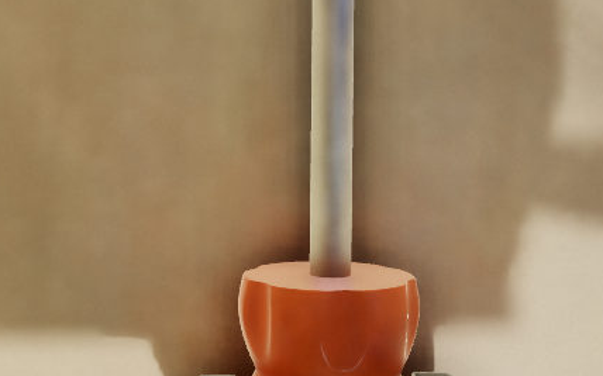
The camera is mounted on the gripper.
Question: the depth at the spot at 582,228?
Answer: Roughly 0.150 meters

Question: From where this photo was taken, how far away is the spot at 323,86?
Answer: Roughly 0.128 meters

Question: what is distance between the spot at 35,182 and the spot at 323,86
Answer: Roughly 0.056 meters

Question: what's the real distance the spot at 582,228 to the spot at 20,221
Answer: Roughly 0.103 meters

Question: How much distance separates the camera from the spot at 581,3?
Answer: Roughly 0.146 meters

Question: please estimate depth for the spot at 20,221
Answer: Roughly 0.143 meters

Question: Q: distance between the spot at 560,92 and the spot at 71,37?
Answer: Roughly 0.089 meters

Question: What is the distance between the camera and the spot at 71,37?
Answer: Roughly 0.141 meters

